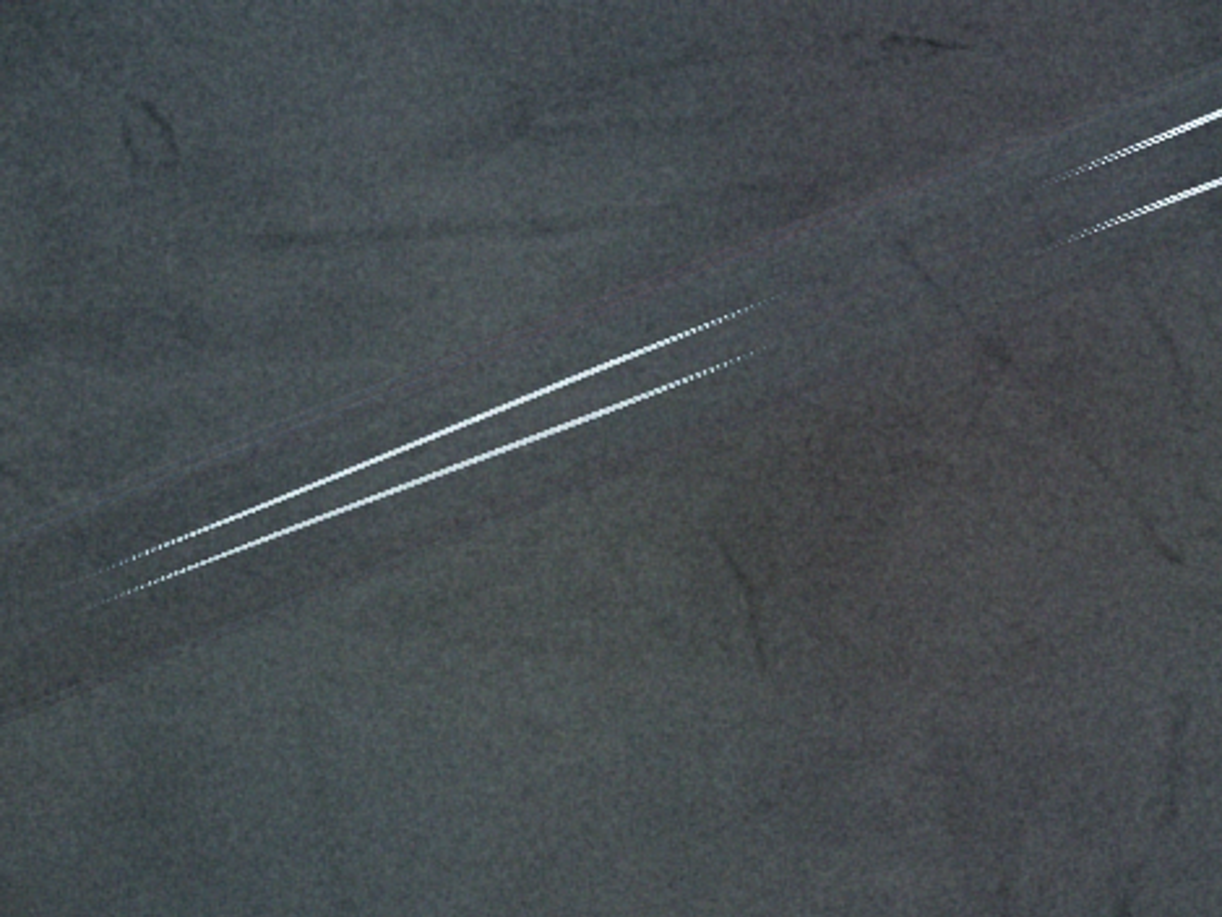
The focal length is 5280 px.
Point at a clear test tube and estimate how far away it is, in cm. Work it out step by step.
Position in the image: (251, 543)
Edge pixels: (641, 278), (707, 442)
Size in pixels = √((707 - 641)² + (442 - 278)²) = 177 px
True size ≈ 1.5 cm
Depth = focal length · true size / size in pixels = 5280 · 1.5 / 177 = 44.7 cm
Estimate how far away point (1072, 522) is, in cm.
44.3
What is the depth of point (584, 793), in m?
0.417
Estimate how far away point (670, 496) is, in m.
0.450
